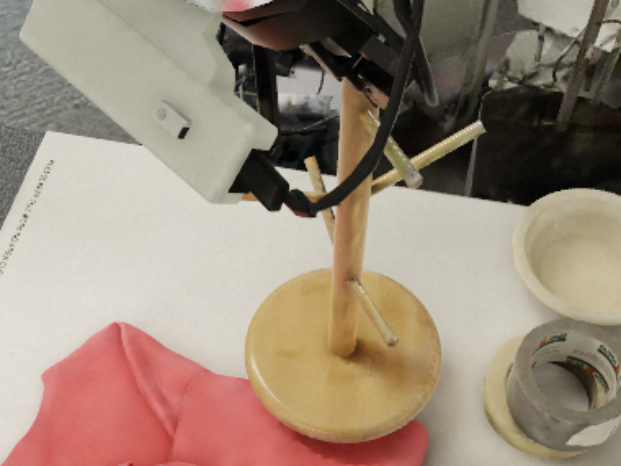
[request] Can you tell me which is farther away, the grey duct tape roll at (562, 435) or the point at (561, 280)?
[reply] point at (561, 280)
[request] What's the z-distance of the cream bowl at (618, 282) from the camera? [mm] Number only.
[reply] 977
[request] distance camera the beige masking tape roll at (504, 427)
[mm] Number only.
[reply] 861
[request] Tell me how far into the scene the wooden mug tree at (339, 385) sits, measured from the camera. [mm] Number only.
[reply] 832
[request] how far the grey duct tape roll at (562, 435) from the wooden mug tree at (339, 385)
[mm] Number only.
[reply] 189
[request] I need to know: is the point at (26, 311) over 480mm from the camera? Return a boolean.
[reply] True
[request] Range to the point at (134, 36)? [mm] Number only.
[reply] 433
[request] Given the point at (301, 64) and the point at (513, 224), return the one closer to the camera.
[reply] point at (513, 224)
